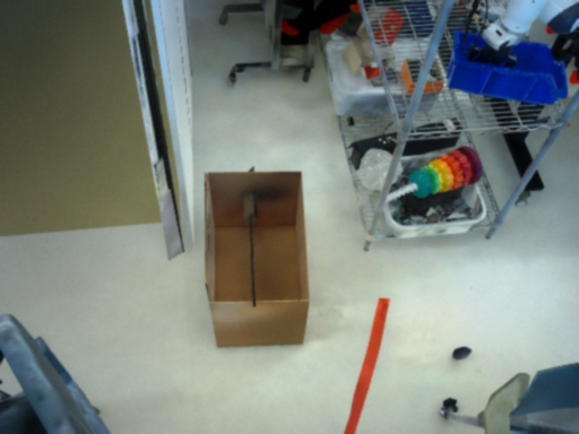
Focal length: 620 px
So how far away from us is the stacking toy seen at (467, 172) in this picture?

224 centimeters.

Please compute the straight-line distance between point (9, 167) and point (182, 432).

130 centimeters.

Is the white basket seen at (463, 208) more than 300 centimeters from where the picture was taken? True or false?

False.

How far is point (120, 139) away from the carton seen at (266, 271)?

94 centimeters.

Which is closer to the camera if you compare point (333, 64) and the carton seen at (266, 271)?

The carton seen at (266, 271).

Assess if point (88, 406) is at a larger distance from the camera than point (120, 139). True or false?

False.

